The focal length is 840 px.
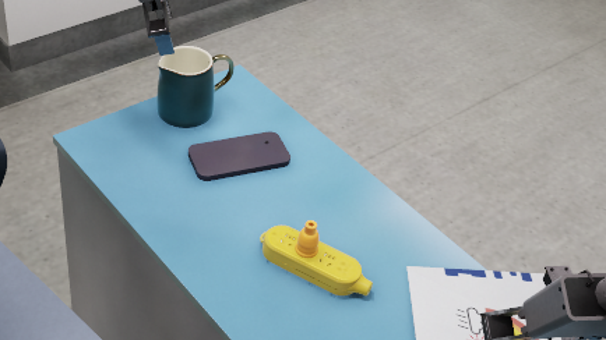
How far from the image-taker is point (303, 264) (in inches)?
48.37

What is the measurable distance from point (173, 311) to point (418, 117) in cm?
184.4

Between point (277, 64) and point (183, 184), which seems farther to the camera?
point (277, 64)

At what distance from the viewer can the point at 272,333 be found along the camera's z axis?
116.7cm

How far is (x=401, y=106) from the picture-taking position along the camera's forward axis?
9.904ft

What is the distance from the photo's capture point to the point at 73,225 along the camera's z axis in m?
1.514

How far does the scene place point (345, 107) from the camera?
9.754ft

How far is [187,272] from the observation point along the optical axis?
122.8 centimetres

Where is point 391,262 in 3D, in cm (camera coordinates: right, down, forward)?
(13.5, 14.2, 129.4)

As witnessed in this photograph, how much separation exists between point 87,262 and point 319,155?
18.64 inches

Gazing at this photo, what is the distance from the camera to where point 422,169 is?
277.9 centimetres

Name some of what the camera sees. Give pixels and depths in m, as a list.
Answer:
- yellow power strip (277, 244): 1.250 m
- purple phone (270, 144): 1.444 m
- dark teal mug (191, 67): 1.490 m

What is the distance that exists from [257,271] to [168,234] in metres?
0.151

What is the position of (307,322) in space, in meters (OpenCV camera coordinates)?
(0.007, 0.215, 1.189)

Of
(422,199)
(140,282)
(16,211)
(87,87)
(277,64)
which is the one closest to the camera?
(140,282)

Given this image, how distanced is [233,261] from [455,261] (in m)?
0.344

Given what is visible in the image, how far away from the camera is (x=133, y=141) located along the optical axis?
1.424 m

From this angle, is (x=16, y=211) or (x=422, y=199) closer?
(x=16, y=211)
